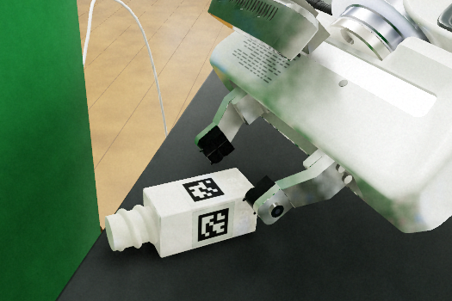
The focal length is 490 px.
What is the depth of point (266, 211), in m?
0.26
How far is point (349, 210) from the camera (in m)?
0.33
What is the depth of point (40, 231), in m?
0.76
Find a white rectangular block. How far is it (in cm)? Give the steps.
Pixel: (213, 196)
Endpoints: (173, 181), (189, 250)
Size in pixels = √((189 − 173)² + (250 − 181)²) = 71 px
Real size ≈ 4.2 cm
Depth = focal length × real size / size in pixels = 490 × 4.2 / 71 = 29.0 cm
